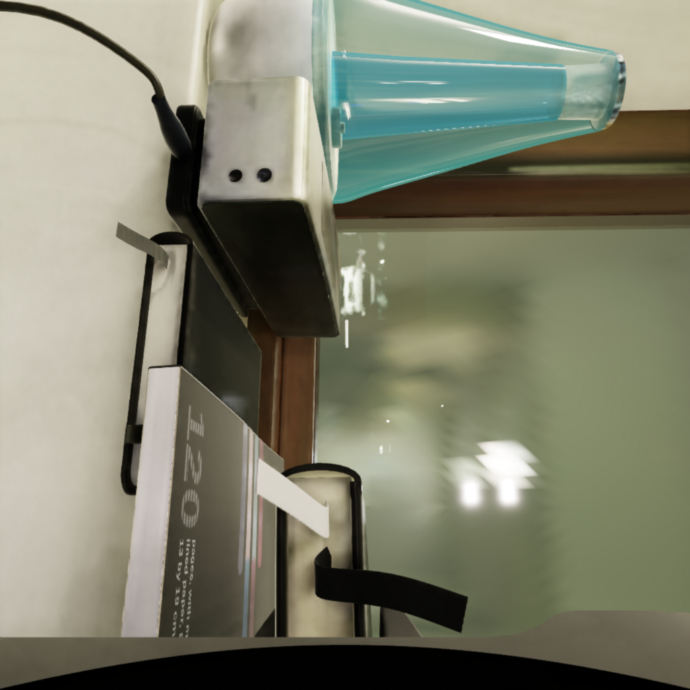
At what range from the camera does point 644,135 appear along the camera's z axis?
41.4cm

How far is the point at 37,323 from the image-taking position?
231mm

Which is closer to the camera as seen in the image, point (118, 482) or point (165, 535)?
point (165, 535)

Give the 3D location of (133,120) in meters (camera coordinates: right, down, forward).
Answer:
(-0.099, -0.105, 0.257)

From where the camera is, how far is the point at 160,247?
7.82 inches

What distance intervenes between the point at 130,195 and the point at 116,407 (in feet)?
0.313

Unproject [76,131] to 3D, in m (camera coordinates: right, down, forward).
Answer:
(-0.125, -0.099, 0.256)

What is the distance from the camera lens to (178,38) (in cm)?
26.9

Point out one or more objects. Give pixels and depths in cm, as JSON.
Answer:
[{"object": "black book", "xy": [333, 583], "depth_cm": 9.3}, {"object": "cable", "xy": [129, 58], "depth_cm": 20.0}]

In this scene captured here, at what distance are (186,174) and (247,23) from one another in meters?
0.100

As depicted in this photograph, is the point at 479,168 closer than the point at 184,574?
No

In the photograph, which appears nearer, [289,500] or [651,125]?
[289,500]

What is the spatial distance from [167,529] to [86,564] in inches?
3.18

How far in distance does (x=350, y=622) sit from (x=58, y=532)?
0.513 feet

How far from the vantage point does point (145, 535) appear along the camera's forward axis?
5.82 inches

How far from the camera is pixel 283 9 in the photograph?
0.266 meters

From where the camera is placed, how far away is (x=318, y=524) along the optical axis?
9.4cm

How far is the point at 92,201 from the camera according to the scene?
9.69 inches
